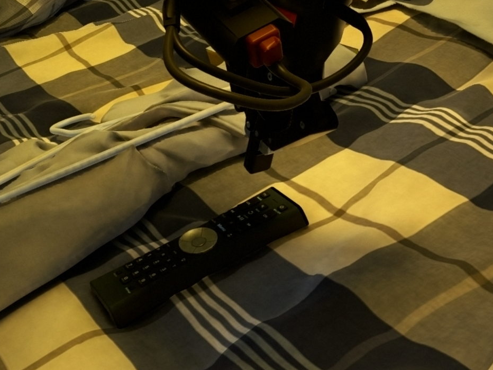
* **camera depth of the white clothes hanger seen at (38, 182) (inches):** 24.4
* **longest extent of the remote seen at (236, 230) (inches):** 7.4
